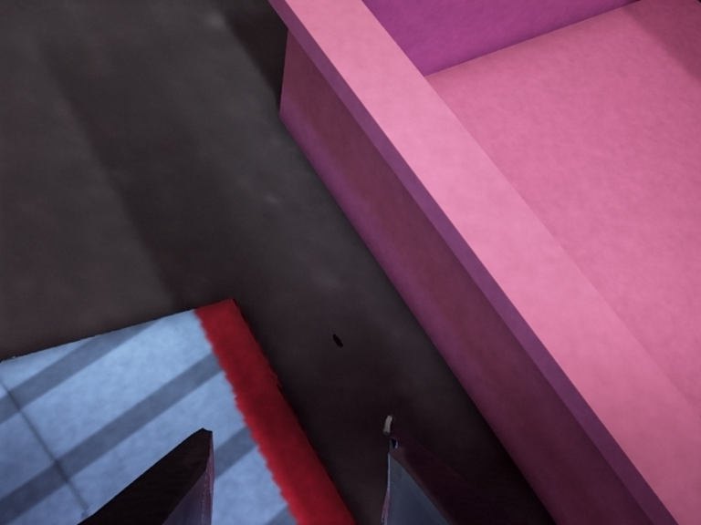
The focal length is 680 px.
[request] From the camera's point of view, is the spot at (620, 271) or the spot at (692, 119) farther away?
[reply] The spot at (692, 119).
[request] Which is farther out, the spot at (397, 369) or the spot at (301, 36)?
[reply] The spot at (397, 369).
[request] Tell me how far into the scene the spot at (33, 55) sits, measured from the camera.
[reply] 0.276 m.
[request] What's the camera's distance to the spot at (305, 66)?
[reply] 0.240 m.
